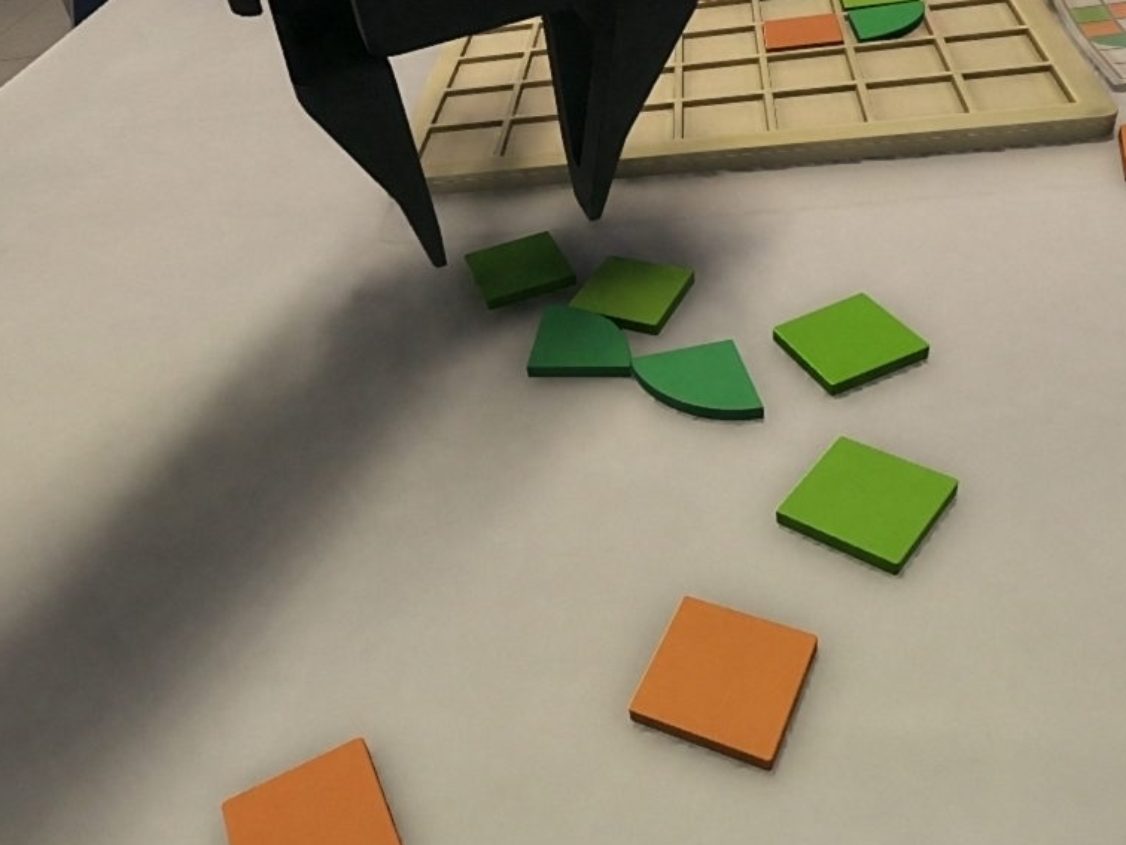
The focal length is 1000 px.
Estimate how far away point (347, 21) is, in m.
0.21
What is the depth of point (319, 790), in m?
0.17
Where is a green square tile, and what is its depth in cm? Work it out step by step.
Location: (895, 513)
Opposite edges: (805, 474), (930, 529)
Span in the image = √((930 - 805)² + (529 - 474)²) = 137 px
True span ≈ 2.6 cm
Distance from the camera = focal length · true span / span in the image = 1000 · 2.6 / 137 = 19.0 cm
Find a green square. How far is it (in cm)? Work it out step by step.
Location: (510, 277)
Opposite edges: (475, 283), (564, 256)
Span in the image = √((564 - 475)² + (283 - 256)²) = 93 px
True span ≈ 2.6 cm
Distance from the camera = focal length · true span / span in the image = 1000 · 2.6 / 93 = 28.0 cm
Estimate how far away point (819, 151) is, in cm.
30.3
